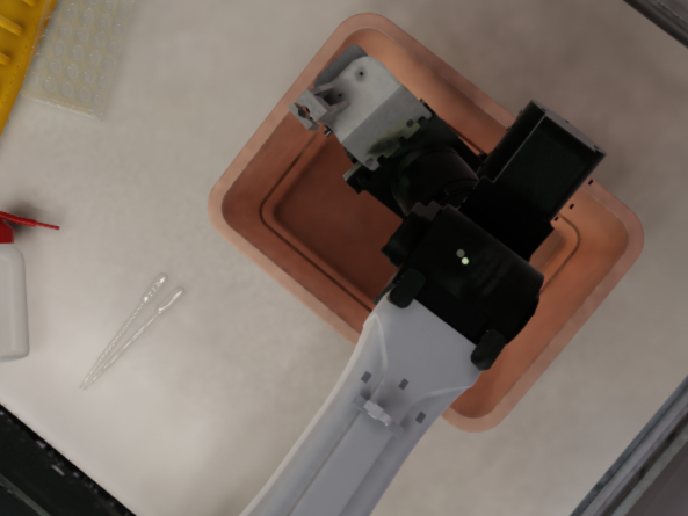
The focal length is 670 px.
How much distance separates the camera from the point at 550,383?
0.656m

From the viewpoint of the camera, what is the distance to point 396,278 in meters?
0.340

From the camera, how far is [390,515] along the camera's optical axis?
67.3cm

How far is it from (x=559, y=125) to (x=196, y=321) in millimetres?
435

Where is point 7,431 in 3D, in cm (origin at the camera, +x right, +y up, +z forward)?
(-35.1, -18.1, 69.9)

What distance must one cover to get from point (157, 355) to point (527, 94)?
1.491 feet

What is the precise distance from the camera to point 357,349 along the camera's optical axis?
1.146 feet

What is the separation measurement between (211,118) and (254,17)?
110mm

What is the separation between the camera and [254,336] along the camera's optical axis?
0.679m

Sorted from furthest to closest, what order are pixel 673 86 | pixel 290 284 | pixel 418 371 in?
pixel 673 86
pixel 290 284
pixel 418 371

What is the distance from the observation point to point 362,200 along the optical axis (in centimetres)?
66.2

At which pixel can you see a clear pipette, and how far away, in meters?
[180, 291], 0.671 meters

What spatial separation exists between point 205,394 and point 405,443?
0.403 m

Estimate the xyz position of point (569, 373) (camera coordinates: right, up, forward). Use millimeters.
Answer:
(221, -114, 655)

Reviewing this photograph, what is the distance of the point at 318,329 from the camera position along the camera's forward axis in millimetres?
674

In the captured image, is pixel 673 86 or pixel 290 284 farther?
pixel 673 86

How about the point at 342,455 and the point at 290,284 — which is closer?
the point at 342,455

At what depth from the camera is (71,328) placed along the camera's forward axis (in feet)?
2.278
